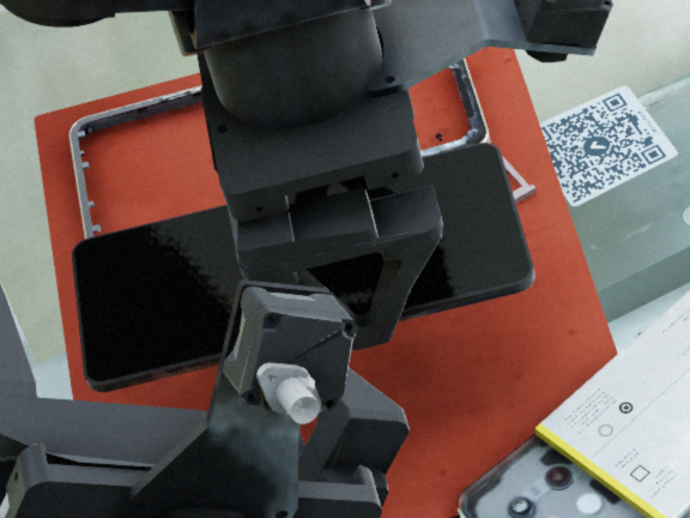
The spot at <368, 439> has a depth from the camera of 69.0cm.
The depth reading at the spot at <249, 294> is 60.3cm.
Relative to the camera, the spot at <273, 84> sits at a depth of 77.0cm.
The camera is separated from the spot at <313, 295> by 61.3cm.
